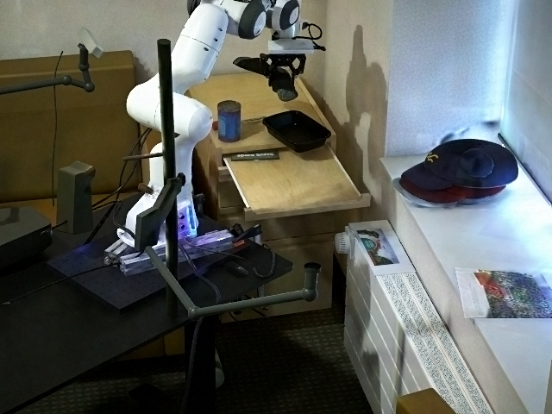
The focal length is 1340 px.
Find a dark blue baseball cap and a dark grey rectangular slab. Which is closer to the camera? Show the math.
Dark blue baseball cap: pixel (475, 154), depth ≈ 376.0 cm
Dark grey rectangular slab: pixel (274, 156), depth ≈ 424.4 cm
Compare the depths: 376.0 < 424.4
Closer to the camera: dark blue baseball cap
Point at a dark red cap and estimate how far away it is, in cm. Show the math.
Pixel: (462, 193)
Endpoints: (405, 189), (492, 195)
Size in pixels = √((492 − 405)² + (195 − 189)²) = 87 px
Real size ≈ 24.8 cm
Distance = focal length × real size / size in pixels = 1340 × 24.8 / 87 = 382.0 cm
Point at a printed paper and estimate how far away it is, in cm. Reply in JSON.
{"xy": [510, 295], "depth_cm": 341.5}
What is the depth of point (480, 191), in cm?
380.6
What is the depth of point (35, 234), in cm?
357.0
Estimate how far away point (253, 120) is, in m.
4.370
